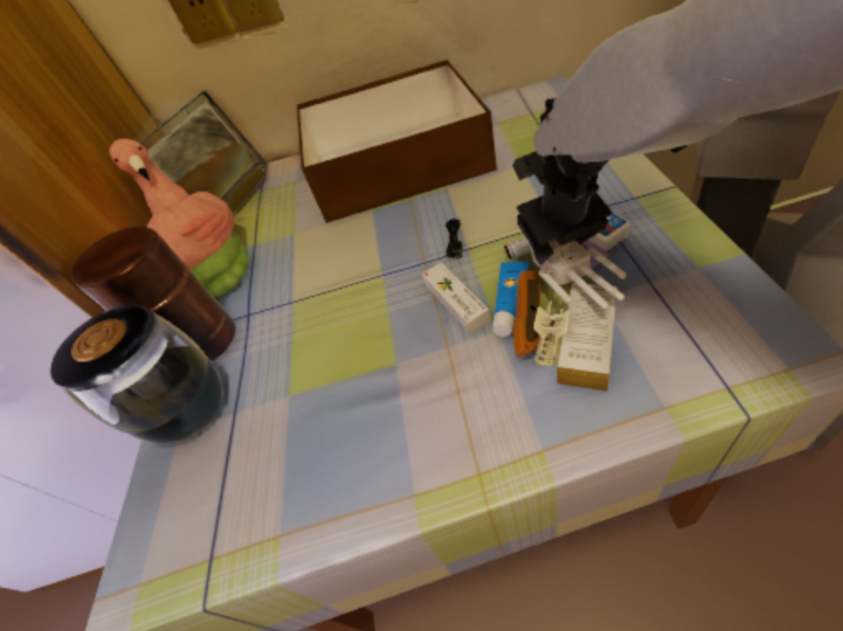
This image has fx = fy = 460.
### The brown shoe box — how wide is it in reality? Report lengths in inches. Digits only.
13.9

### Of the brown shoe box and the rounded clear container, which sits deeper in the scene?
brown shoe box

